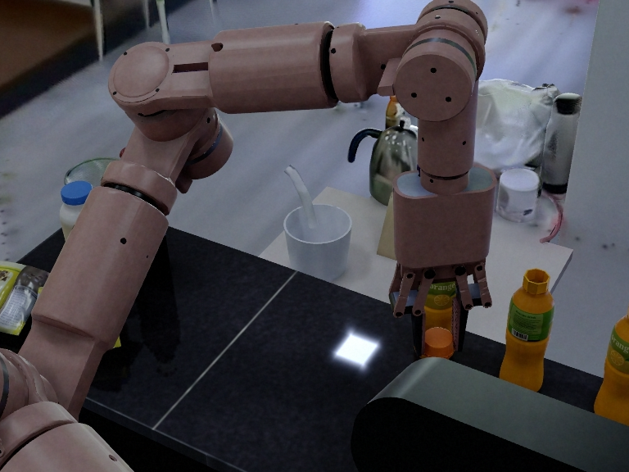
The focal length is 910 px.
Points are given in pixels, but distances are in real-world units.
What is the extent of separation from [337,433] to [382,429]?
69.1cm

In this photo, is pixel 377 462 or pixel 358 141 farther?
pixel 358 141

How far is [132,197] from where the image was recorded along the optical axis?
75.1 cm

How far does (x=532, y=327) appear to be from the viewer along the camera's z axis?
3.204 ft

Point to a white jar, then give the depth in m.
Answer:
(519, 195), 1.993 m

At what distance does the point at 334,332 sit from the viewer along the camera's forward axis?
3.735 ft

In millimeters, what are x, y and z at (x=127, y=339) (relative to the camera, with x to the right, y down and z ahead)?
(-234, 130, 1135)

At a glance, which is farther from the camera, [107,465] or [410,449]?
[107,465]

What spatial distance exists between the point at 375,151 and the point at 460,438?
5.770 ft

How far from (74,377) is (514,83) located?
5.354 ft

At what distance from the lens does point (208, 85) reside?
2.398 ft

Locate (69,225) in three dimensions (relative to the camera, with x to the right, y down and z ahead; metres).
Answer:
(-0.303, -0.013, 1.116)

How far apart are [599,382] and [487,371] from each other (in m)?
0.12

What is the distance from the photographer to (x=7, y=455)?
60.4cm

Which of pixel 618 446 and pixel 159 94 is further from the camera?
pixel 159 94

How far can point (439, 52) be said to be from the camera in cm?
63.3

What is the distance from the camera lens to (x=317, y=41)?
688 millimetres

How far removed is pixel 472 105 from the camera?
0.74 metres
